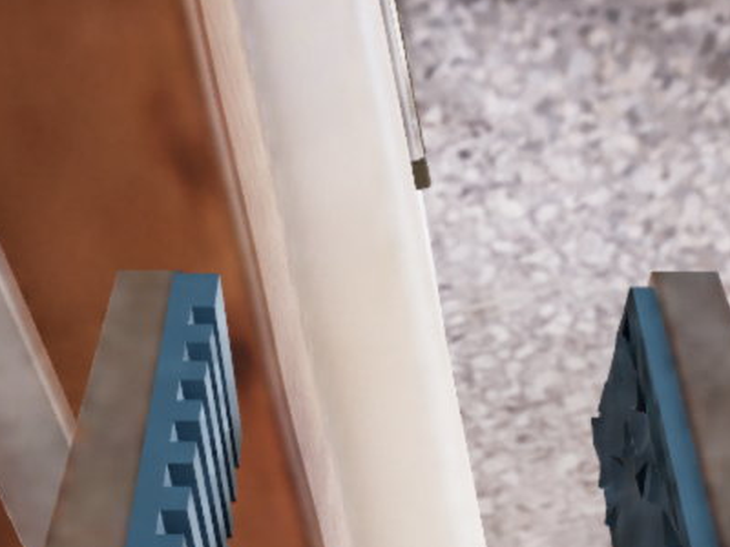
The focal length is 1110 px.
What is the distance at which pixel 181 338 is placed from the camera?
9.2cm

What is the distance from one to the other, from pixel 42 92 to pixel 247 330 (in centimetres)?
4.5

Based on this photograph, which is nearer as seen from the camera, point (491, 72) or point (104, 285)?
point (104, 285)

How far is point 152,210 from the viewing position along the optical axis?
15.9 cm

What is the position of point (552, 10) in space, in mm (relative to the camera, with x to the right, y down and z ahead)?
(169, -239, 1000)

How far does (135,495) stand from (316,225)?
126 millimetres

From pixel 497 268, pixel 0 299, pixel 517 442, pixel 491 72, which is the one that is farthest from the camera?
pixel 517 442

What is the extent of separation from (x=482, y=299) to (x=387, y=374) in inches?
35.20

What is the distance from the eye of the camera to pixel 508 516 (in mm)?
1195

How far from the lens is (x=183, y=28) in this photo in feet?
0.492

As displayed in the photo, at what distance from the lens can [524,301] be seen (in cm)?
110.4

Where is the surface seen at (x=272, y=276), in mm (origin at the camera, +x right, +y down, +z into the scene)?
(-15, 0, 177)

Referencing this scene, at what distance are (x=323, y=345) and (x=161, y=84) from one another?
2.98 inches

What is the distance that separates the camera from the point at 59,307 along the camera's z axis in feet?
0.541

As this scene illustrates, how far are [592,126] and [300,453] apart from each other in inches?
35.70

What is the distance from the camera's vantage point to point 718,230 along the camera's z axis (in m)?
1.076

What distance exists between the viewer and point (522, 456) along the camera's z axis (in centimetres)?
116.8

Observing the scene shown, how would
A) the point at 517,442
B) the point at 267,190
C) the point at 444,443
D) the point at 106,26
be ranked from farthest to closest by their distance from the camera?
the point at 517,442
the point at 444,443
the point at 267,190
the point at 106,26

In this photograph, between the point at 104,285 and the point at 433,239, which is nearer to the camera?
the point at 104,285

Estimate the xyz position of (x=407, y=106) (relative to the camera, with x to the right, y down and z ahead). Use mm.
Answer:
(9, -35, 231)

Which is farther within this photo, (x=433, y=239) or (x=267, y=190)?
(x=433, y=239)

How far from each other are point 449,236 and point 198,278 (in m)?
0.987

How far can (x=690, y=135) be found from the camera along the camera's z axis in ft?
3.419
